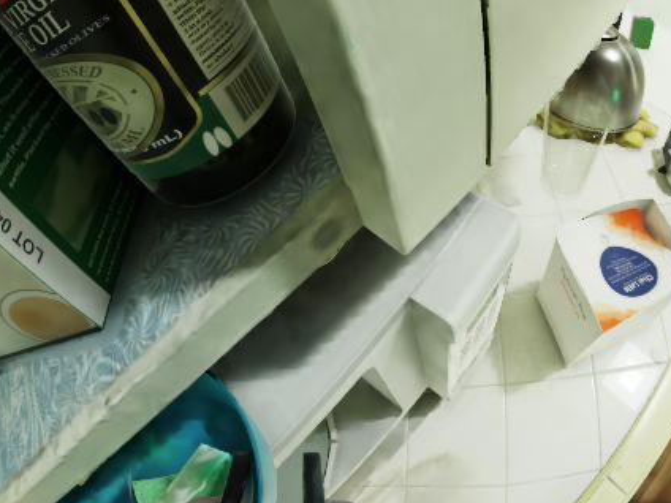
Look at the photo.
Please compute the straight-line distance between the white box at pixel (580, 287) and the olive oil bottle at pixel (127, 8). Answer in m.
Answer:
0.37m
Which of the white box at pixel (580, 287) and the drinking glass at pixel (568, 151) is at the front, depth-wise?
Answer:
The white box
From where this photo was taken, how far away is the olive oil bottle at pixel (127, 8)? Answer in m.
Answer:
0.07m
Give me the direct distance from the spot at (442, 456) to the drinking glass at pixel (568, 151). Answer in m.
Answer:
0.37m
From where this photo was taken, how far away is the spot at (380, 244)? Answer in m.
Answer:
0.22m
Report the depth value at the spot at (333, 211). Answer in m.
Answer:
0.12m
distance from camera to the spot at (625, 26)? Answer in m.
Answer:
0.88m
